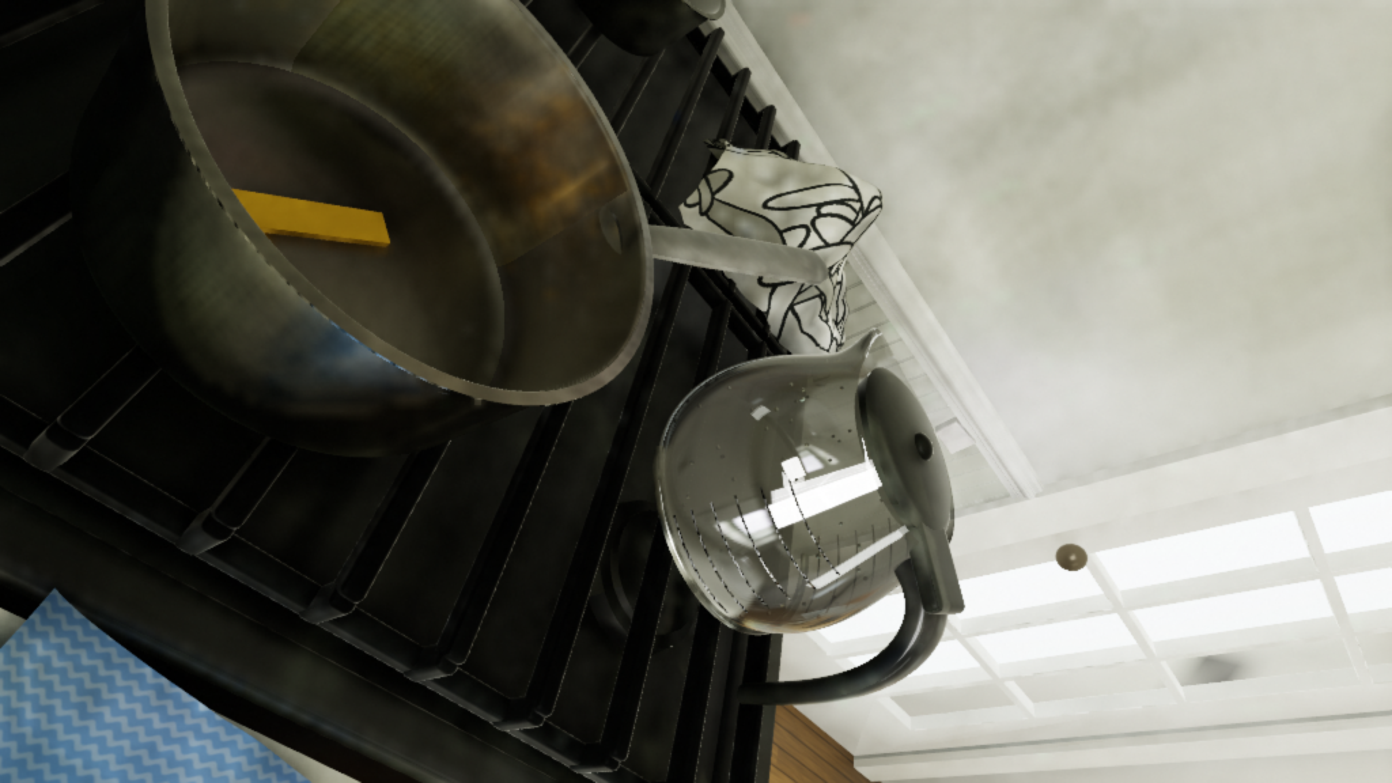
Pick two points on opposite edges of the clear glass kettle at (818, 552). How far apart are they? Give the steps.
True size ~ 18.1 cm
Endpoints: (768, 357), (856, 697)
Apparent size = sqrt((856 - 768)**2 + (697 - 357)**2) = 351 px
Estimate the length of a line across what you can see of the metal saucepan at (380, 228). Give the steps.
True size ~ 23.4 cm
Endpoints: (75, 228), (690, 228)
Apparent size = 690 - 75 = 615 px
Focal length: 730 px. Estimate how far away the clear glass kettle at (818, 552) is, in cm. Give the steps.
Depth = focal length * true size / apparent size = 730 * 18.1 / 351 = 37.6 cm
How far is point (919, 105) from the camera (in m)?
0.88
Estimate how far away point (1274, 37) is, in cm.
76.8
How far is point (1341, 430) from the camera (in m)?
1.06
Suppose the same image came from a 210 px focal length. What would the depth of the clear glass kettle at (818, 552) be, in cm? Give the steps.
Depth = focal length * true size / apparent size = 210 * 18.1 / 351 = 10.8 cm
